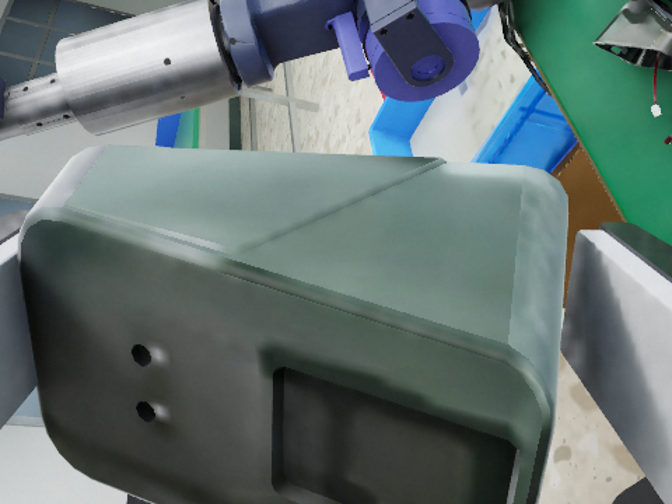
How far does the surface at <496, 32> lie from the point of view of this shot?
Around 1164 mm.
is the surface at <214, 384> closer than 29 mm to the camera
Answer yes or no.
no
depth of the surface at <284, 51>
The surface at <284, 51> sits about 504 mm away.
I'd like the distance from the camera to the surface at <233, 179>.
Approximately 74 mm.
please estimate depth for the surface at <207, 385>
It's about 66 mm away.
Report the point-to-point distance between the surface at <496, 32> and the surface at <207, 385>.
1204 mm or so.
